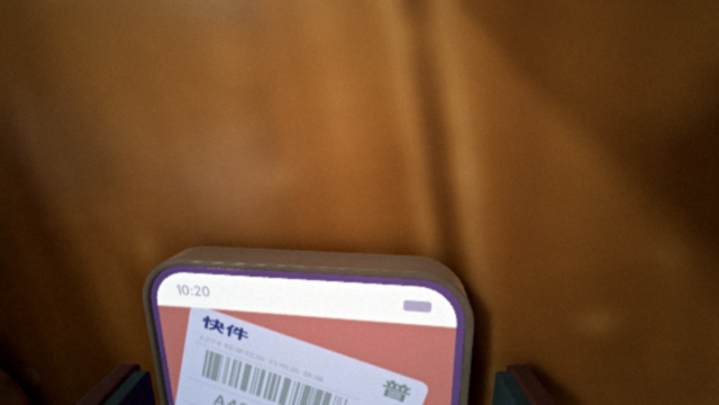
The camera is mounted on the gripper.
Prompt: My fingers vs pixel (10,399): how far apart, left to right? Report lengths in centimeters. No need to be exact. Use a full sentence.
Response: The left-right offset of pixel (10,399) with respect to the end effector is 10 cm to the left.

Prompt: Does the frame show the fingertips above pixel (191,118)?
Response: No.

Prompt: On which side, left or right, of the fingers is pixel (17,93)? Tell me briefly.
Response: In this image, pixel (17,93) sits on the gripper's left.

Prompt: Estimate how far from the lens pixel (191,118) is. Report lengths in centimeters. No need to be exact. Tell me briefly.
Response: Measured from the camera, pixel (191,118) is 8 cm away.

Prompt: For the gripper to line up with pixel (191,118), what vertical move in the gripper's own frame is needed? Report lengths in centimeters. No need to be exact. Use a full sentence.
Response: In the tool frame, the up-or-down offset from the tool line to pixel (191,118) is 6 cm up.

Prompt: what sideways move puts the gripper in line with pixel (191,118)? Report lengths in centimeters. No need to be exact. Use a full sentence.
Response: The TCP must translate sideways to align with pixel (191,118), by 3 cm to the left.

